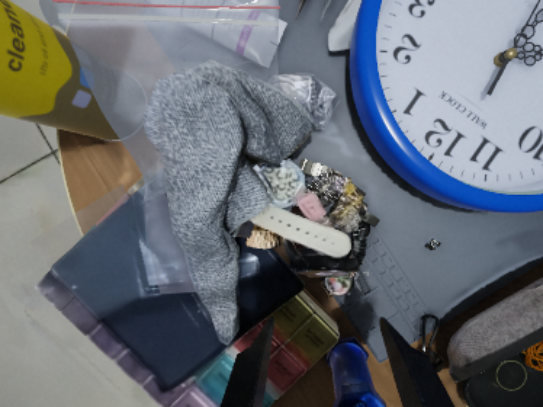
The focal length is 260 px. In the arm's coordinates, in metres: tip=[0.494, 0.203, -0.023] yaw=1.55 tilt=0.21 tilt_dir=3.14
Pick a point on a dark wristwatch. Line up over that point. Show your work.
Dark wristwatch: pixel (341, 268)
Going straight down, the gripper lands at: (321, 276)
Offset right in the image ≈ 0.015 m
Offset up in the image ≈ 0.016 m
Image right, in the arm's axes = (cos(yaw), sin(yaw)) = (cos(1.55), sin(1.55)) = (0.021, 1.000)
Image up, in the arm's axes = (-sin(yaw), cos(yaw)) = (-1.000, 0.021)
Move = offset right × image right + offset up × image up = 0.015 × (0.021, 1.000) + 0.016 × (-1.000, 0.021) = (-0.016, 0.015) m
Goal = tip + move = (0.494, 0.203) + (-0.016, 0.015) = (0.478, 0.218) m
Distance to move = √((-0.016)² + 0.015²) = 0.022 m
Lined up before moving (within 0.02 m)? 0.022 ≥ 0.02, so no
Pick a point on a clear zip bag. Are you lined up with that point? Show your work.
Clear zip bag: pixel (189, 29)
Going straight down, the gripper lands at: (321, 276)
Offset right in the image ≈ -0.084 m
Offset up in the image ≈ 0.173 m
Image right, in the arm's axes = (cos(yaw), sin(yaw)) = (cos(1.55), sin(1.55)) = (0.021, 1.000)
Image up, in the arm's axes = (-sin(yaw), cos(yaw)) = (-1.000, 0.021)
Move = offset right × image right + offset up × image up = -0.084 × (0.021, 1.000) + 0.173 × (-1.000, 0.021) = (-0.175, -0.080) m
Goal = tip + move = (0.494, 0.203) + (-0.175, -0.080) = (0.319, 0.123) m
Distance to move = √((-0.175)² + (-0.080)²) = 0.192 m
Lined up (within 0.02 m)? 0.192 ≥ 0.02, so no
